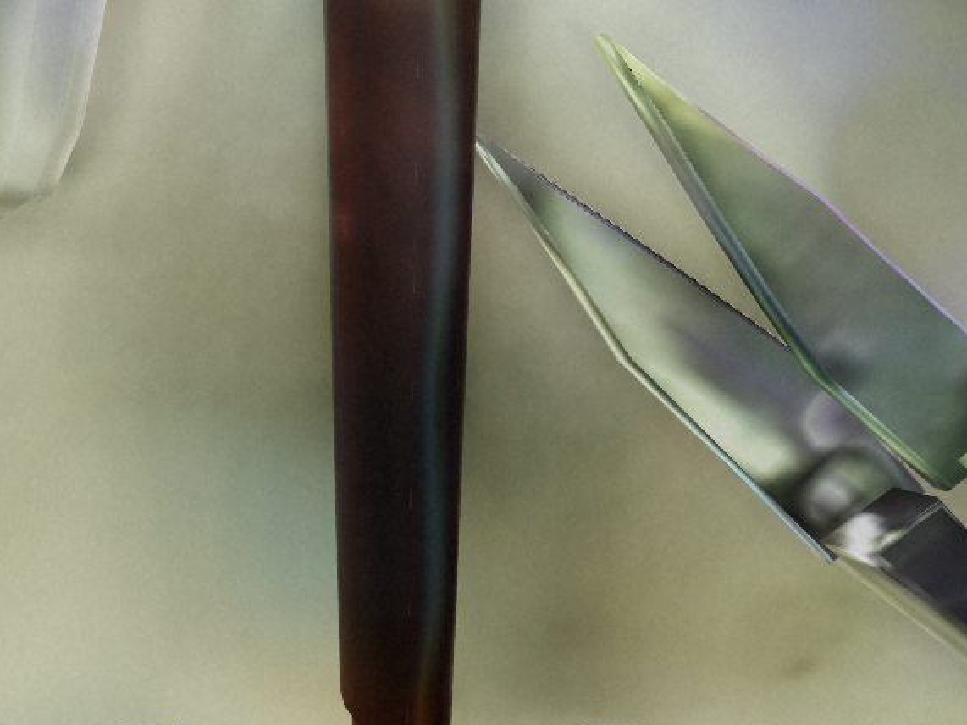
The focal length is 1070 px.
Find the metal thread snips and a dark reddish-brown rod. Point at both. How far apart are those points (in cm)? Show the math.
Metal thread snips: pixel (922, 378), depth: about 8.7 cm
Dark reddish-brown rod: pixel (390, 193), depth: about 7.9 cm
Difference in the image plane: about 4.6 cm
Depth difference = 8.7 - 7.9 = 0.8 cm
Total distance = sqrt(difference in the image plane^2 + depth difference^2) = sqrt(4.6^2 + 0.8^2) = 4.7 cm
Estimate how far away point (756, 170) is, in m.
0.080
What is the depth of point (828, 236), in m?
0.082
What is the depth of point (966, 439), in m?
0.090
